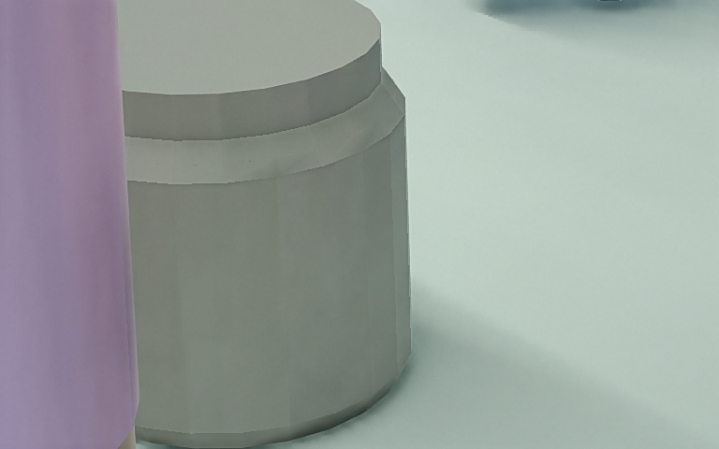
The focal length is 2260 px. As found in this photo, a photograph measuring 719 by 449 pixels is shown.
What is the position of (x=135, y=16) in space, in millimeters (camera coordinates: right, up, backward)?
(-43, 40, -430)

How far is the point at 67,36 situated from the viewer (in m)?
0.25

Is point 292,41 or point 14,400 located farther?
point 292,41

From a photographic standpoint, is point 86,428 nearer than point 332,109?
Yes

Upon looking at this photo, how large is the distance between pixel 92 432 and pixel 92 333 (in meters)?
0.01

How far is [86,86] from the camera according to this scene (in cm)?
25.6

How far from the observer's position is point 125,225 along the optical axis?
0.28m

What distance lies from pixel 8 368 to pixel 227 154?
141mm

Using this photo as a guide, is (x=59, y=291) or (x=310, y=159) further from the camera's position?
(x=310, y=159)

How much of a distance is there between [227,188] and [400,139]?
40 mm

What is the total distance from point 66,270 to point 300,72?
0.14 meters

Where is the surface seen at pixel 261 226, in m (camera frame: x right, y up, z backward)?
(-0.017, 0.000, -0.398)

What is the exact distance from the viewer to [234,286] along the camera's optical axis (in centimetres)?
40.1

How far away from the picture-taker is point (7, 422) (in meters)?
0.26

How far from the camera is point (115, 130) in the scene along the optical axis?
0.872 feet

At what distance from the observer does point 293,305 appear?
1.332 ft

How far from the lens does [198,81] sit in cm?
39.6

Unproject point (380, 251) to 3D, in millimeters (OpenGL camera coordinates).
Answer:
(4, -5, -417)

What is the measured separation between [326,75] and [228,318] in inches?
1.85

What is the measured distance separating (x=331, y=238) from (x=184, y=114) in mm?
36

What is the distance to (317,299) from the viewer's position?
1.339 feet
